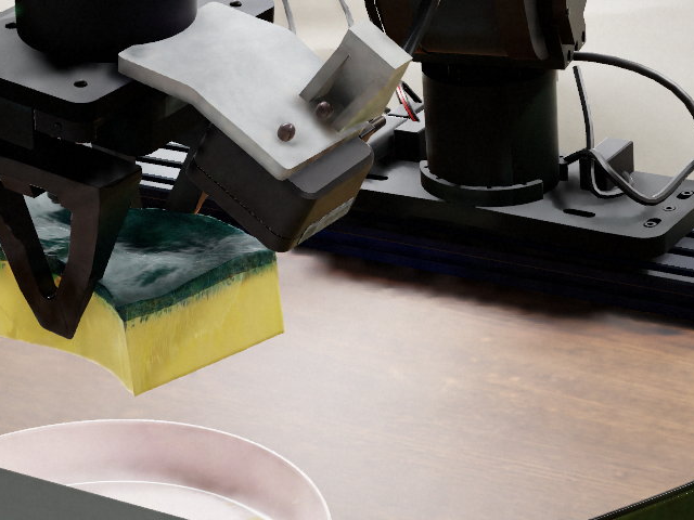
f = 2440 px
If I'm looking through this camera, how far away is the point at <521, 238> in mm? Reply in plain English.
About 1138 millimeters.

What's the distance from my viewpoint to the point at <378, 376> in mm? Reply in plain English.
Roughly 1058 millimeters.

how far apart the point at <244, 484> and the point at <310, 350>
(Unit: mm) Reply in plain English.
It comes to 153 millimeters.

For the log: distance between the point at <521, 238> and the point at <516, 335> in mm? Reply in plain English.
Around 68 millimeters, point to point.

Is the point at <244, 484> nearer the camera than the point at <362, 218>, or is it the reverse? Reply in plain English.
The point at <244, 484> is closer to the camera.

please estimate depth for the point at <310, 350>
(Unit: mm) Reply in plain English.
1086 millimeters from the camera.

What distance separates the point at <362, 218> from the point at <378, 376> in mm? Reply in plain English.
approx 145 millimeters

